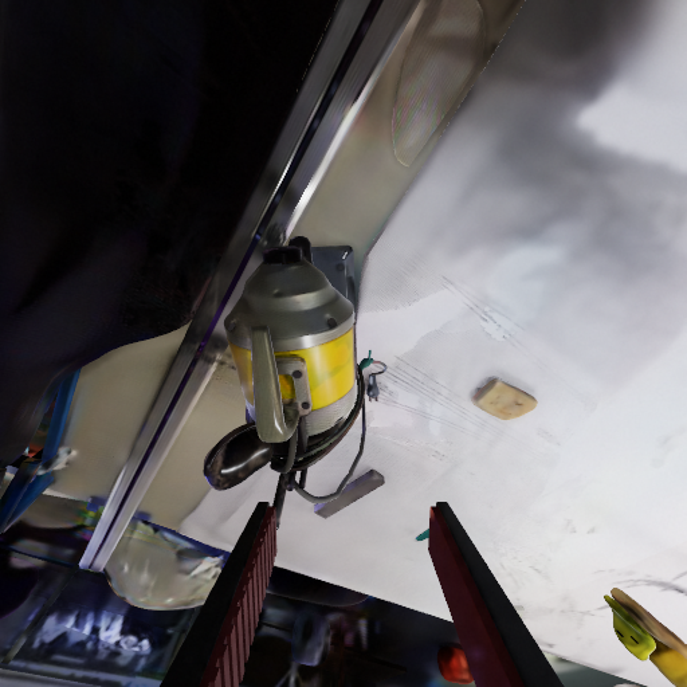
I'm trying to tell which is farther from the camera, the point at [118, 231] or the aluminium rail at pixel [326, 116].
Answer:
The point at [118, 231]
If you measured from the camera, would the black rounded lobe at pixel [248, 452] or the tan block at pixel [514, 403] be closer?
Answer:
The black rounded lobe
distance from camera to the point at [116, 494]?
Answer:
74.9 centimetres
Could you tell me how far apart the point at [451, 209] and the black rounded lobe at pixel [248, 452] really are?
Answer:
43.8 centimetres
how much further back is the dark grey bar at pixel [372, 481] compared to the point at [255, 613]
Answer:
60.7 centimetres
